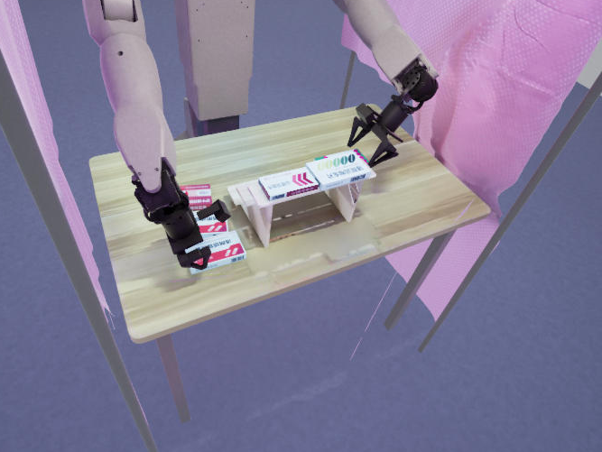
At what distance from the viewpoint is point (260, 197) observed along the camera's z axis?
0.85 m

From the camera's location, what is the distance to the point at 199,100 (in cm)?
119.4

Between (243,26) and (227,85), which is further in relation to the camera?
(227,85)

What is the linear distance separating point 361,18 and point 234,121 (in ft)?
1.66

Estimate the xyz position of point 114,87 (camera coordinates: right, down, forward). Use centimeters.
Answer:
(-34.7, -25.7, 73.2)

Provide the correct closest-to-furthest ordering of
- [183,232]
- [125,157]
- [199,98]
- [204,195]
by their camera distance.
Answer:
[125,157], [183,232], [204,195], [199,98]

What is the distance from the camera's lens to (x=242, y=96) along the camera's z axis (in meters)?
1.25

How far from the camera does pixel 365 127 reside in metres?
1.06

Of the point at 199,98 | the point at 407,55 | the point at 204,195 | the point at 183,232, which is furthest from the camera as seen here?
the point at 199,98

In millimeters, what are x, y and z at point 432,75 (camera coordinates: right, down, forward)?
(303, -348, 940)

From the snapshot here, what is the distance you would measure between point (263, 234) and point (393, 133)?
0.40 metres

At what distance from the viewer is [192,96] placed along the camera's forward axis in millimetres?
1235

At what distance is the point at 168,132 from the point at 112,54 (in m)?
0.18

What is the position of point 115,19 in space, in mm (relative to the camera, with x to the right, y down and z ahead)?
(-375, -416, 795)

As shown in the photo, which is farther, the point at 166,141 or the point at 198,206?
the point at 198,206

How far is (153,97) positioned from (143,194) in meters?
0.19

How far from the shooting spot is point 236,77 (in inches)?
47.01

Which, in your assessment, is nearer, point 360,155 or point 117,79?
point 117,79

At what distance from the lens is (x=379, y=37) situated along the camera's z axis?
1.01 metres

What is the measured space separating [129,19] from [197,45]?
283 millimetres

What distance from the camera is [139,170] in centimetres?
68.6

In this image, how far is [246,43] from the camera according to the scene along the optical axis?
113.5 centimetres

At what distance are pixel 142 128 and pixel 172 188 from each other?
0.403 ft
